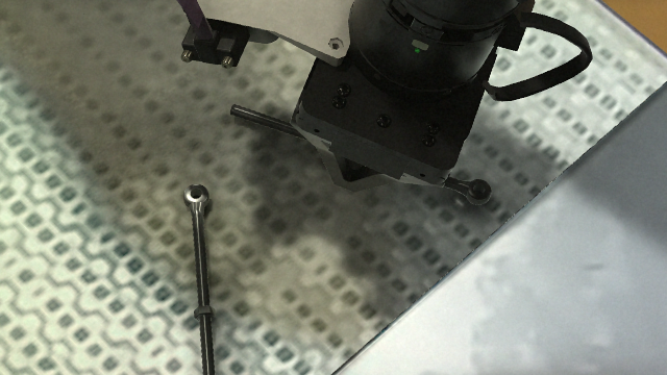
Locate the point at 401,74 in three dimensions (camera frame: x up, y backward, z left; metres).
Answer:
(0.044, -0.671, -0.026)

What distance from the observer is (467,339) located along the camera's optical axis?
57.6 cm

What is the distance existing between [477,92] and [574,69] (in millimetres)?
41

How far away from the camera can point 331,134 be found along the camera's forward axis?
68.1 centimetres

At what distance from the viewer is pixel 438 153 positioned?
679 mm

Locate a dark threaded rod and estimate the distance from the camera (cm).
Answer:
(272, 121), 79.3 cm

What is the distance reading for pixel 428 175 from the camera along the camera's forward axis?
0.682m

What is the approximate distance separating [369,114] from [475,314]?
0.127 m

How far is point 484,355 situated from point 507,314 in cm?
1.7

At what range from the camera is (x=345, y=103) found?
67.8 cm

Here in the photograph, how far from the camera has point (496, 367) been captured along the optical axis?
57.1 centimetres

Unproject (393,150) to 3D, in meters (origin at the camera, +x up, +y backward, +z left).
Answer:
(0.014, -0.675, -0.023)

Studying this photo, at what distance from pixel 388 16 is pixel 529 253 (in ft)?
0.372

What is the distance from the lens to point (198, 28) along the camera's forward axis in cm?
68.7

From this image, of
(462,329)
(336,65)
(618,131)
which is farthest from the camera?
(336,65)

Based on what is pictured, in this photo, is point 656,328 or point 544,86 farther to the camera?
point 544,86

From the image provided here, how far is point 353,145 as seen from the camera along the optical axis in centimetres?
68.1

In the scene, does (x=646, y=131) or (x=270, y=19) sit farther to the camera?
(x=270, y=19)
